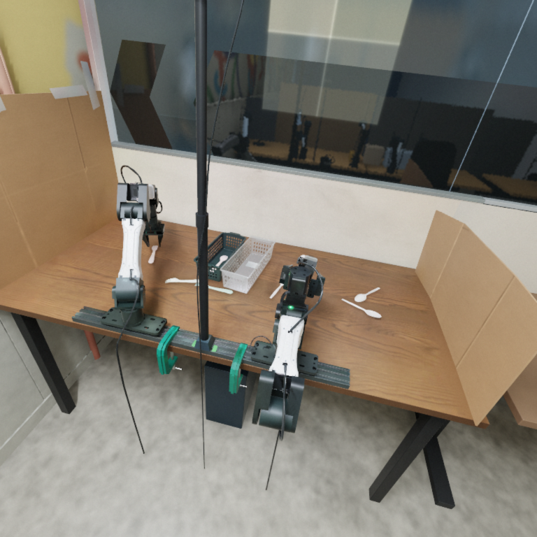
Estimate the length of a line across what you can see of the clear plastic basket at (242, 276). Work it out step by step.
Real size ≈ 14.3 cm
Opposite edges: (234, 253), (261, 272)
Size in the image = √((261 - 234)² + (272 - 253)²) = 33 px
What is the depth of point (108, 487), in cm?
121.8
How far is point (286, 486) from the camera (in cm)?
128.6
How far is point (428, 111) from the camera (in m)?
1.163
